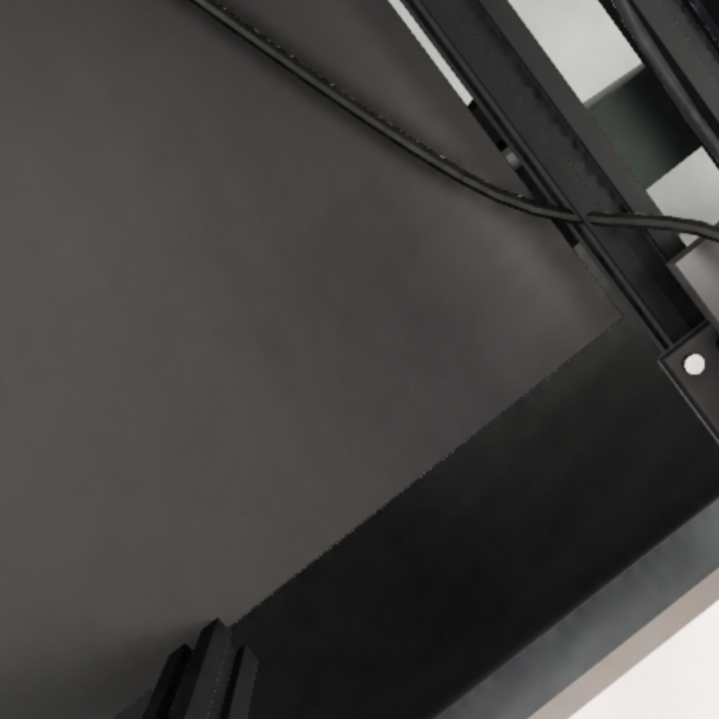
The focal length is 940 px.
<question>Quick one: the spot at [708, 391] nearer the lens than the spot at [551, 581]?
(A) Yes (B) No</question>
<answer>(A)</answer>
<question>Which is closer to the camera if you compare the spot at [294, 640] and the spot at [361, 276]?
(A) the spot at [294, 640] (B) the spot at [361, 276]</question>
<answer>(B)</answer>
<question>How far into the scene is the spot at [465, 242], counting from the camera?
(A) 25cm (B) 43cm</question>
<answer>(B)</answer>
<question>Estimate the camera's range to the spot at [121, 83].
(A) 222cm (B) 128cm (C) 73cm (D) 42cm</question>
<answer>(D)</answer>
<question>Tell me the distance between the camera and the spot at [7, 11].
(A) 95cm (B) 63cm (C) 42cm</question>
<answer>(C)</answer>
<question>How far is it from the spot at [294, 640] over to the spot at [7, 11]?
(A) 69cm (B) 7cm (C) 14cm (D) 32cm</question>
<answer>(A)</answer>
